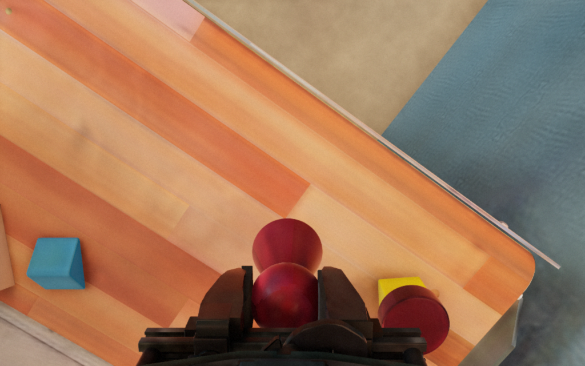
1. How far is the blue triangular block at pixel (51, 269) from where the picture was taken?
0.288m
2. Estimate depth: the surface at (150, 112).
0.282m
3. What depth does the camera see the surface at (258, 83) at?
0.278m
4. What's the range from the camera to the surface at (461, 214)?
0.299m
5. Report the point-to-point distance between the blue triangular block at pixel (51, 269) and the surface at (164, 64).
0.154m
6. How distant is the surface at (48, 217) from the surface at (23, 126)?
0.062m
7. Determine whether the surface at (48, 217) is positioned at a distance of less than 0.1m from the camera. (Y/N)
N
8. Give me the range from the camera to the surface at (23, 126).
0.284m
